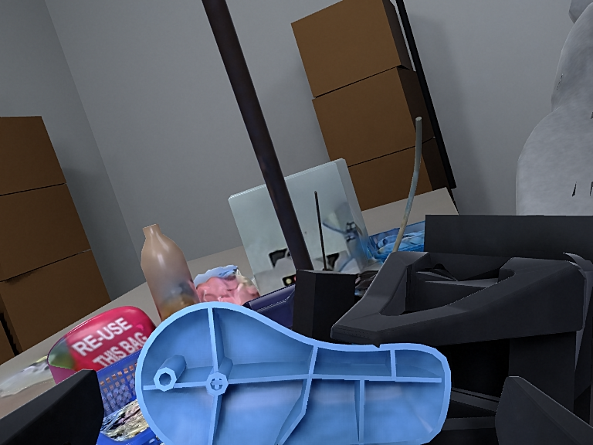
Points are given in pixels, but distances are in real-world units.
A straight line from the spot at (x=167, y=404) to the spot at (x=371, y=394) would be 0.051 m long.
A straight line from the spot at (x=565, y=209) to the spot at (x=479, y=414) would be 0.175 m long.
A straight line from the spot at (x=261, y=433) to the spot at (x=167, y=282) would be 0.832 m long.
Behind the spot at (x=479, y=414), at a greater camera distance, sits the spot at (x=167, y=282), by 0.762 m.
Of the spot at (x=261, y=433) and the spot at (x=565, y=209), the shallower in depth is the spot at (x=261, y=433).
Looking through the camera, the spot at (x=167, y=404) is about 0.126 m away.
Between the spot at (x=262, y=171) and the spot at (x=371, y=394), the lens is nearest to the spot at (x=371, y=394).
